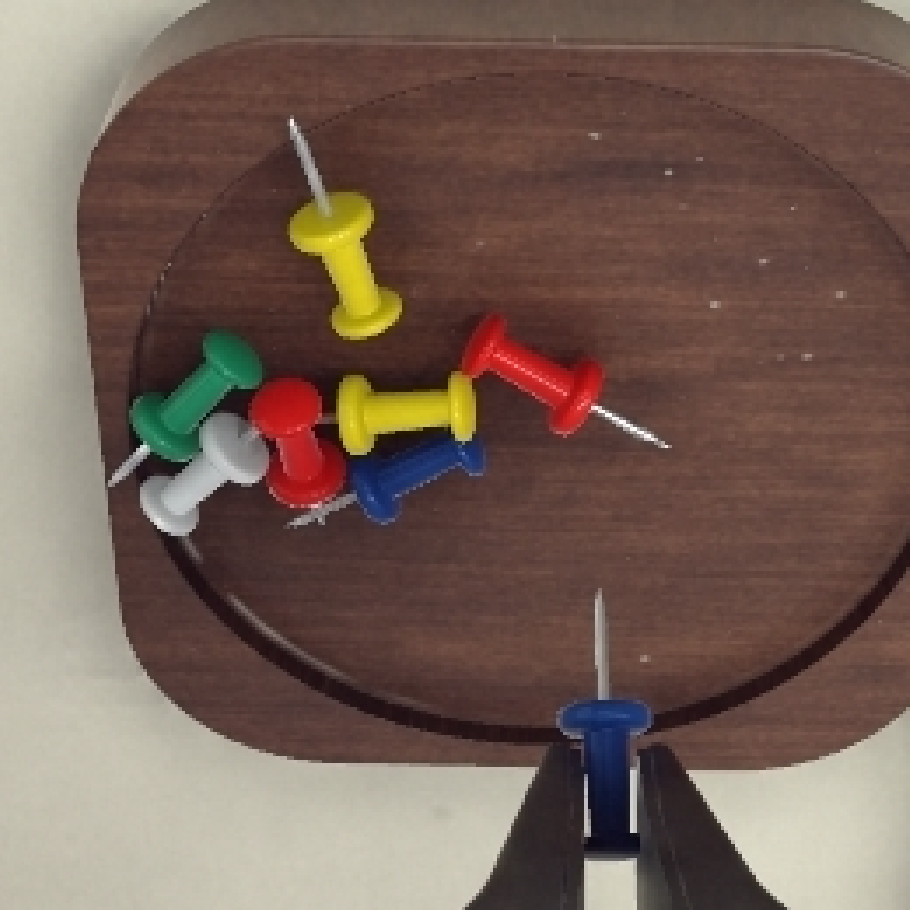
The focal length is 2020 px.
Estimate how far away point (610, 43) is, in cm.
18.0
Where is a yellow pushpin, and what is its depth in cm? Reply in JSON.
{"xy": [341, 236], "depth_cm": 18.5}
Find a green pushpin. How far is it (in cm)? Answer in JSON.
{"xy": [243, 369], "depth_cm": 19.5}
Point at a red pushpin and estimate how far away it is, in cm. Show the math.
Pixel: (488, 348)
Edge pixels: (469, 343), (661, 439)
Size in the image = sqrt((661 - 469)^2 + (439 - 343)^2) = 215 px
Physical size ≈ 2.2 cm
Depth = focal length * physical size / size in the image = 2020 * 2.2 / 215 = 20.7 cm
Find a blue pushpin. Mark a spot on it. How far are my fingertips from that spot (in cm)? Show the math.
Where the fingertips would meet: at (613, 810), depth ≈ 17.4 cm
Blue pushpin: at (600, 768), depth ≈ 17.0 cm
Forward = object depth - fingertip depth = 17.0 - 17.4 = -0.4 cm
Right of the fingertips ≈ -0.1 cm
Down from the fingertips ≈ -0.5 cm
Straight-line distance = sqrt(forward^2 + right^2 + down^2) = sqrt((-0.4)^2 + (-0.1)^2 + (-0.5)^2) = 0.6 cm
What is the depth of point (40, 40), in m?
0.196
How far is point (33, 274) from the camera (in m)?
0.210
